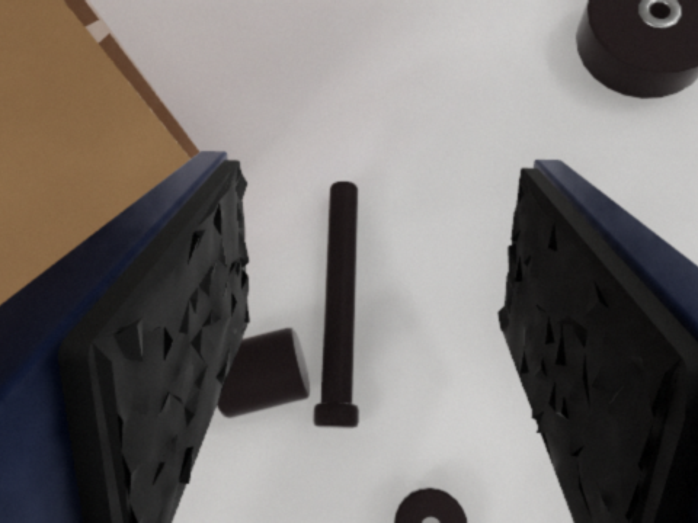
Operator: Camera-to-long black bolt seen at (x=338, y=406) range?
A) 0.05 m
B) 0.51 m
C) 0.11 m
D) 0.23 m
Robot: C)
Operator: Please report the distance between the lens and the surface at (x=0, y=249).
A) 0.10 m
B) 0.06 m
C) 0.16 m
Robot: A)
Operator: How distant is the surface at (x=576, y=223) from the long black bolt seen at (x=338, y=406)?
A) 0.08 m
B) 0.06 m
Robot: B)
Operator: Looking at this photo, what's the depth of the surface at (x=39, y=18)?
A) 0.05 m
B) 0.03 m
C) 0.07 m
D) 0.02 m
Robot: C)
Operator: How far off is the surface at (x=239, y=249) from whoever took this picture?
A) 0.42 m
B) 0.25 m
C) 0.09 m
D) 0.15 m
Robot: C)
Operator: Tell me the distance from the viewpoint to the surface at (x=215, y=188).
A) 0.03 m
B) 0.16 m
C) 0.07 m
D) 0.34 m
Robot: C)
